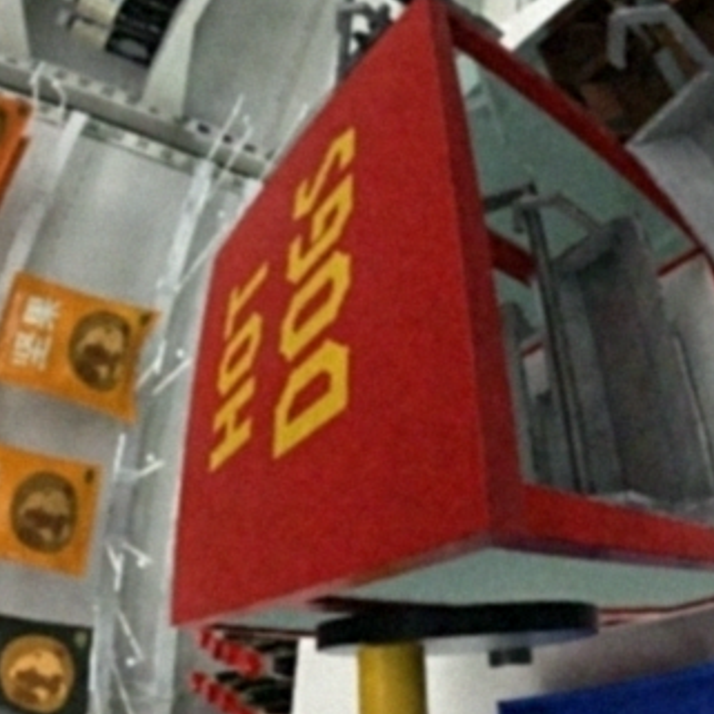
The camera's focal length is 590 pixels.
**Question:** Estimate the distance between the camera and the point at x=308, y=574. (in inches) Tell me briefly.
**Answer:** 4.2 inches from the camera.

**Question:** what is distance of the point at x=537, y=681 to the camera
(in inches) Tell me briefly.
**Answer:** I'd say 10.4 inches.

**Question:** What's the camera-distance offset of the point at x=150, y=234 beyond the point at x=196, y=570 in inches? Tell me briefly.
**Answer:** The point at x=150, y=234 sits 32.2 inches further back.

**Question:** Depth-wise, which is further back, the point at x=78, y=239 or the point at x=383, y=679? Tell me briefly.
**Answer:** Farther: the point at x=78, y=239

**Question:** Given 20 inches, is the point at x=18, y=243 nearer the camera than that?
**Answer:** no

